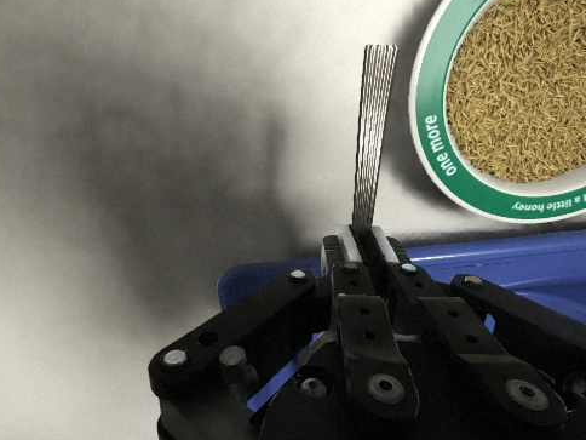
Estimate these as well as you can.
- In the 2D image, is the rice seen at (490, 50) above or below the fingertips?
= above
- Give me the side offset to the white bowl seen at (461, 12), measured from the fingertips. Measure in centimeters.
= 5.9 to the right
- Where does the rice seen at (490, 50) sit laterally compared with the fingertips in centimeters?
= 8.4 to the right
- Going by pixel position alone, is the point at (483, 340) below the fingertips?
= yes
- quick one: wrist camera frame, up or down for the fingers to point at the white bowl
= up
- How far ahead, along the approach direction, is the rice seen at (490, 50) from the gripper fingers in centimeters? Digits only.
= 8.4
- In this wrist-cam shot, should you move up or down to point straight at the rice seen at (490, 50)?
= up
